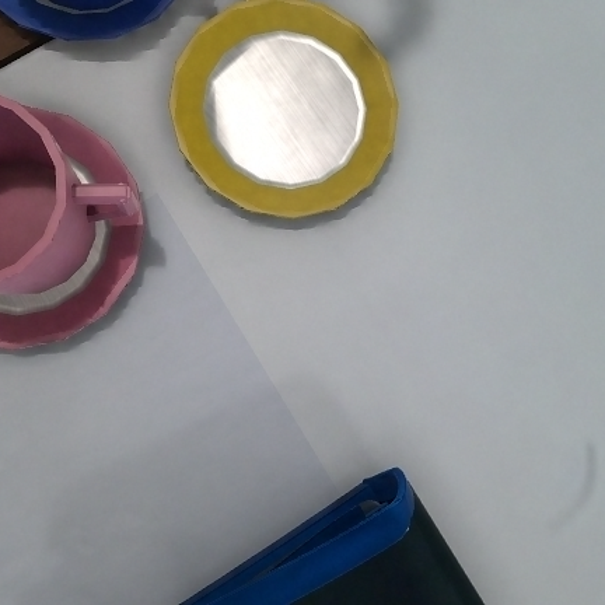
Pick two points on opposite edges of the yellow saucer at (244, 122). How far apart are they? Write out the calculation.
Real span ≈ 9.2 cm
Opposite edges: (170, 89), (396, 124)
Span in the image = sqrt((396 - 170)^2 + (124 - 89)^2) = 229 px
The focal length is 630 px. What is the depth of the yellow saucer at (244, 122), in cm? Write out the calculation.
Depth = focal length * real span / span in the image = 630 * 9.2 / 229 = 25.3 cm
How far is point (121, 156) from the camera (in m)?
0.256
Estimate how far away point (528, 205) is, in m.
0.280
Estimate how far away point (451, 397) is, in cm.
26.7
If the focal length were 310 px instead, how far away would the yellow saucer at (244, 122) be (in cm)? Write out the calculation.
Depth = focal length * real span / span in the image = 310 * 9.2 / 229 = 12.5 cm
